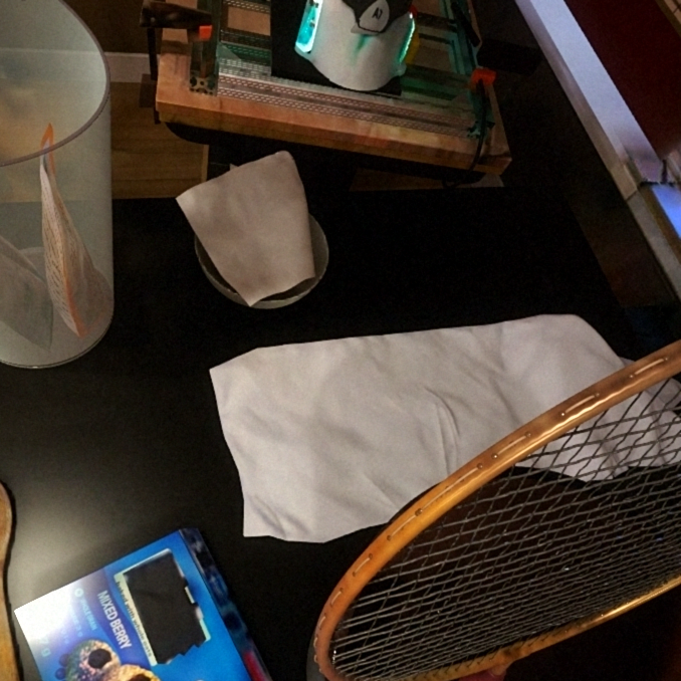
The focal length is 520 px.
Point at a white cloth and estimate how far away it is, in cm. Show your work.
Location: (252, 238)
Edge pixels: (230, 169), (288, 289)
Span in the image = √((288 - 230)² + (289 - 169)²) = 133 px
Actual span ≈ 16.5 cm
Distance from the camera = focal length · actual span / span in the image = 520 · 16.5 / 133 = 64.5 cm
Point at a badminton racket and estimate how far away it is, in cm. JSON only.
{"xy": [477, 472], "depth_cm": 14.6}
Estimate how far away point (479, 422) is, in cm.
66.6
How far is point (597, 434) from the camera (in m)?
0.659
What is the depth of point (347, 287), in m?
0.711
